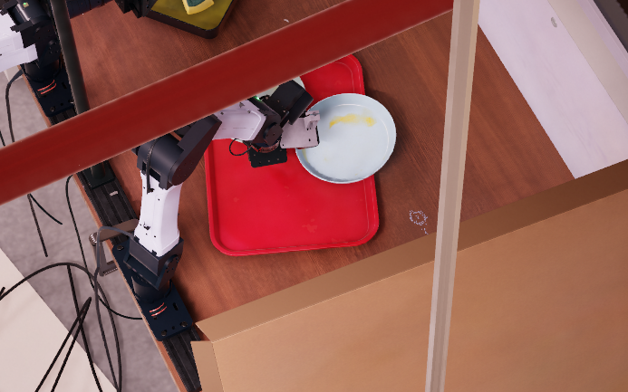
Q: Ranking the point at [69, 371] and the point at [168, 208] by distance from the camera, which comes out farther? Answer in a sentence.
A: The point at [69, 371] is further away.
Q: Could you work out the distance between the point at [614, 239] and the point at [168, 208]? Tell me briefly.
A: Around 0.80 m.
Q: Could you estimate how much farther the point at [338, 253] is from the camera than the point at [614, 239]? Tell me briefly.
A: 0.72 m, approximately.
Q: Give the depth of the point at [495, 24] relative to the camera. Tell me briefly.
A: Looks like 3.96 m.
Q: The point at [519, 270]: more than 7 m from the lens or not?
A: No
Q: Taking depth into account, what's the distance between the point at [519, 270] and the point at [112, 309]? Tell me briefly.
A: Somewhere around 1.70 m.
